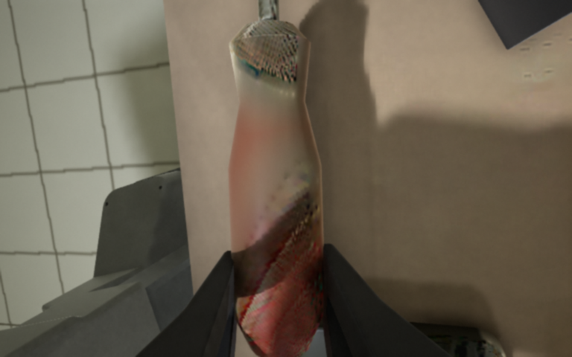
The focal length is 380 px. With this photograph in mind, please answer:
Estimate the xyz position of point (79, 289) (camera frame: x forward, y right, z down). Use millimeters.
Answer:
(862, -466, 251)

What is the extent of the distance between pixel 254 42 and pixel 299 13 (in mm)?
47

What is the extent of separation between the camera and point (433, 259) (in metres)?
0.132

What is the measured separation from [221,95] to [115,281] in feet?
2.730

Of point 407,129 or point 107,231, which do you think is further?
point 107,231

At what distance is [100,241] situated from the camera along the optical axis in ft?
3.269

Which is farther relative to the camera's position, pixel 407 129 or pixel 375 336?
pixel 407 129

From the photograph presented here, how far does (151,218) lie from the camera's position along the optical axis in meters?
0.957

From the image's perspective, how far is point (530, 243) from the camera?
0.402 feet

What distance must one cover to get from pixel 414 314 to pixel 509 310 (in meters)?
0.030

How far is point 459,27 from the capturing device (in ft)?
0.388

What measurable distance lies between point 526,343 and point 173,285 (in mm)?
630

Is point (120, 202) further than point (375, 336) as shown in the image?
Yes

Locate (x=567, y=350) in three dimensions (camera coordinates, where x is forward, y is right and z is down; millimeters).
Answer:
(125, 92, 56)

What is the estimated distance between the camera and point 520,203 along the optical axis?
12.2 cm

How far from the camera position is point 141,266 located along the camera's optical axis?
2.974ft

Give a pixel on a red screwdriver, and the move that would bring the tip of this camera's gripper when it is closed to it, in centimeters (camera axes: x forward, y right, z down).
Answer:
[279,187], offset (-2.1, 0.1, -2.3)

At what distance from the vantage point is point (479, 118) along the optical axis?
12.1cm
